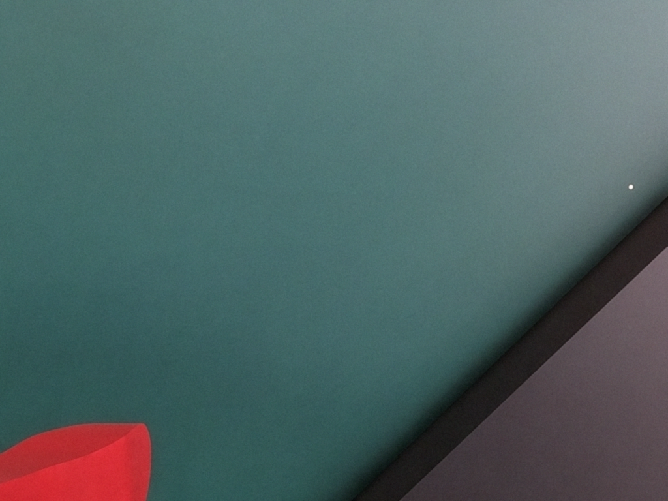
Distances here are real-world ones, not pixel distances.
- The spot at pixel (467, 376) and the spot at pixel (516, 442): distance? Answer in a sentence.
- The distance separating the spot at pixel (467, 376) and the spot at pixel (516, 442) is roughly 17mm.
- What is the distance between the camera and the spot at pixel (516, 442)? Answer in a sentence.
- The camera's distance to the spot at pixel (516, 442) comes out to 127mm.
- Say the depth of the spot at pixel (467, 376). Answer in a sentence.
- The spot at pixel (467, 376) sits 140mm from the camera.
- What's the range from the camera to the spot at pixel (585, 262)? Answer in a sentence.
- Along the camera's viewing axis, the spot at pixel (585, 262) is 136mm out.
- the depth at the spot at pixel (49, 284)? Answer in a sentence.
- The camera is separated from the spot at pixel (49, 284) by 138mm.
